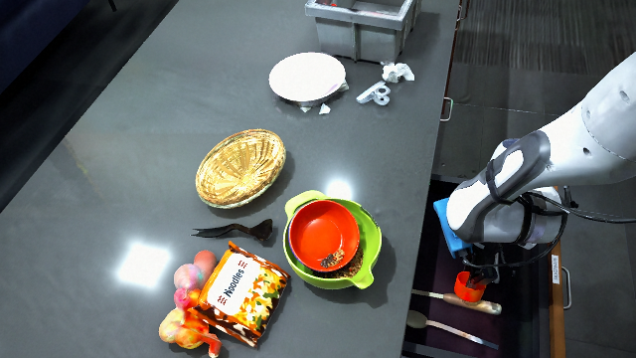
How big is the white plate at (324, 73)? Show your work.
Physical span ≈ 20.9 cm
Opposite edges: (269, 77), (344, 77)
Apparent span = 344 - 269 = 75 px
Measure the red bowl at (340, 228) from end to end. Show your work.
Physical span ≈ 13.9 cm
Opposite edges: (324, 200), (324, 271)
Apparent span = 271 - 200 = 71 px
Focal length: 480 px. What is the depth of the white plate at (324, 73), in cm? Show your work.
Depth = focal length · physical span / apparent span = 480 · 20.9 / 75 = 133.8 cm
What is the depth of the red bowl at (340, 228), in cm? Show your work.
Depth = focal length · physical span / apparent span = 480 · 13.9 / 71 = 94.0 cm
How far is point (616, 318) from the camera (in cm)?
178.2
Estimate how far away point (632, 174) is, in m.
0.570
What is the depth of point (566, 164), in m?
0.590
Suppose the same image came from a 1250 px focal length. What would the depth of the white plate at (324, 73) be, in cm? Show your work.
Depth = focal length · physical span / apparent span = 1250 · 20.9 / 75 = 348.3 cm
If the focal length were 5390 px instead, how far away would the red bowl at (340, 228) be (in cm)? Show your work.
Depth = focal length · physical span / apparent span = 5390 · 13.9 / 71 = 1055.2 cm
